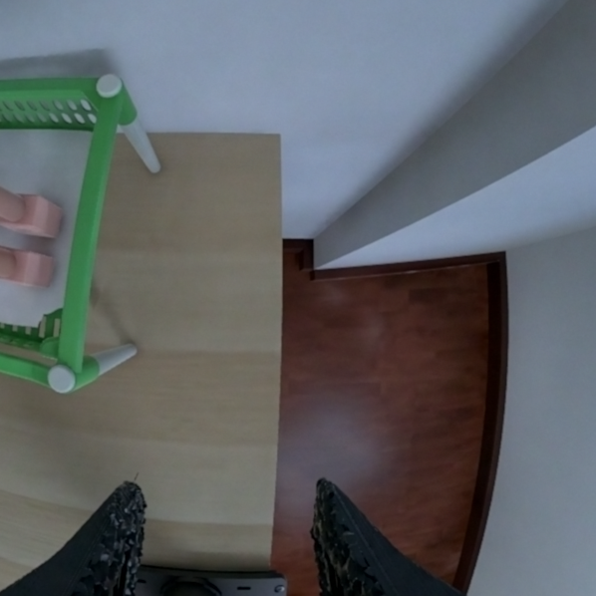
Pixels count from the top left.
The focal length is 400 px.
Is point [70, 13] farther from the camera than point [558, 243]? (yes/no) No
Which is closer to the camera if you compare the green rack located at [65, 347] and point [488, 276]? green rack located at [65, 347]
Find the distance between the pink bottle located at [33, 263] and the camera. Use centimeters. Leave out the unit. 20.9
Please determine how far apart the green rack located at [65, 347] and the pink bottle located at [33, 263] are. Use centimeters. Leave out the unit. 5.9
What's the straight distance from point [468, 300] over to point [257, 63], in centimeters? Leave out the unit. 114.7
